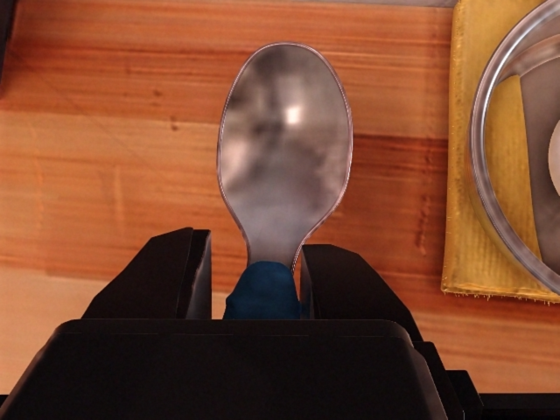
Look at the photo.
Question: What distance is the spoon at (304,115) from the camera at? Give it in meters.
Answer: Close to 0.121m.

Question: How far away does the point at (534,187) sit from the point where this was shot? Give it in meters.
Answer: 0.168m from the camera.

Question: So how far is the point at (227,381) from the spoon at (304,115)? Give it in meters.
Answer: Around 0.094m, point to point.

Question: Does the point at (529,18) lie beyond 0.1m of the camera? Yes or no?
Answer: Yes.

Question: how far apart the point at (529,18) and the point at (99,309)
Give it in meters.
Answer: Around 0.138m.

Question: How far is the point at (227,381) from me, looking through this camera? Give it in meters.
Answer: It's roughly 0.033m from the lens.

